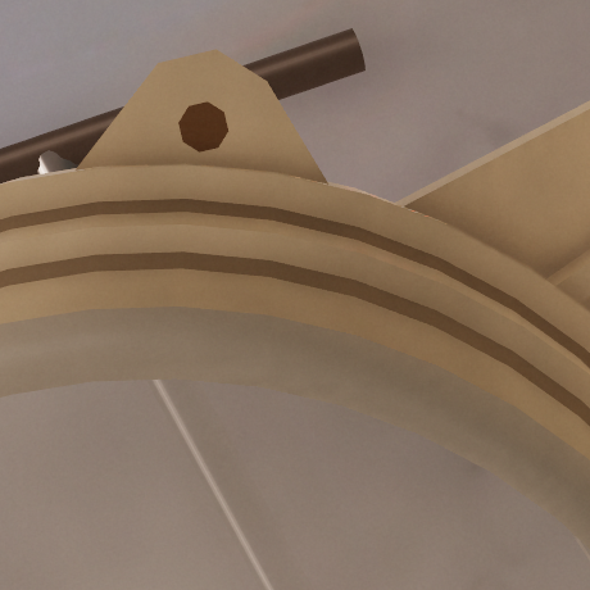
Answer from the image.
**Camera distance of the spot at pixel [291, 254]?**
3.2 inches.

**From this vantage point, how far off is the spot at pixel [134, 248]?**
3.1 inches.

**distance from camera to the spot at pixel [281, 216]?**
3.3 inches.

